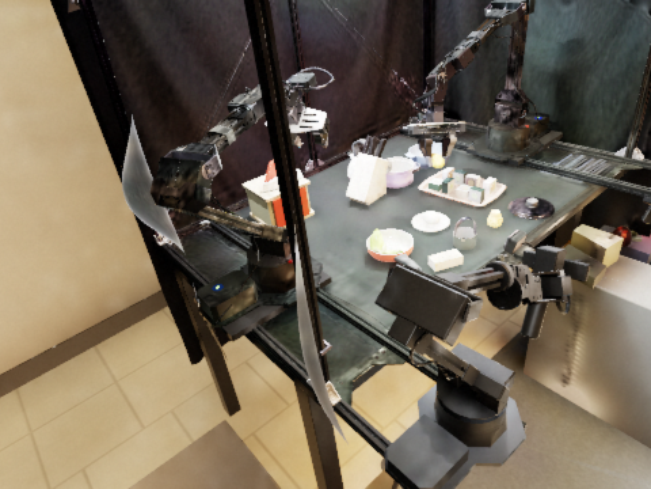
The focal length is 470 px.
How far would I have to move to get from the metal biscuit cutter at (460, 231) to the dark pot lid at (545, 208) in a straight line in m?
0.25
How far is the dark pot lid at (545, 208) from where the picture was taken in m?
1.25
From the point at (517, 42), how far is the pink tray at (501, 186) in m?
0.42
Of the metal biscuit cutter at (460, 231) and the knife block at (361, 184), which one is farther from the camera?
knife block
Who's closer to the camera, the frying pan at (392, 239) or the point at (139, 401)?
frying pan at (392, 239)
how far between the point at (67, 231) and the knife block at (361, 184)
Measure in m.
1.29
